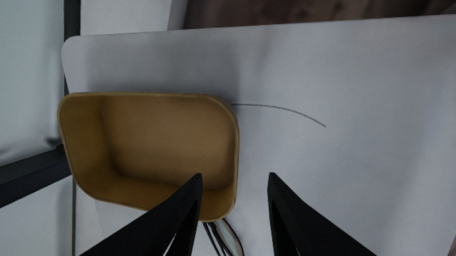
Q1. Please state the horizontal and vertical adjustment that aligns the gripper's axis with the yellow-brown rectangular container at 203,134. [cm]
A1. 3.4 centimeters left, 1.3 centimeters down

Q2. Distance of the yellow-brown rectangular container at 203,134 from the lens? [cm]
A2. 18.6 centimeters

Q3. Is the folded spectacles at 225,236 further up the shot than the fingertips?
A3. no

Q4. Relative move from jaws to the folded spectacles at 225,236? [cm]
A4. 0.9 centimeters left, 11.1 centimeters down, 3.5 centimeters forward

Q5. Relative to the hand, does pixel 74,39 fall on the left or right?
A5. left

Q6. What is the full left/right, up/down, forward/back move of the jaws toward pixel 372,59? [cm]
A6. 10.1 centimeters right, 6.0 centimeters up, 7.3 centimeters forward

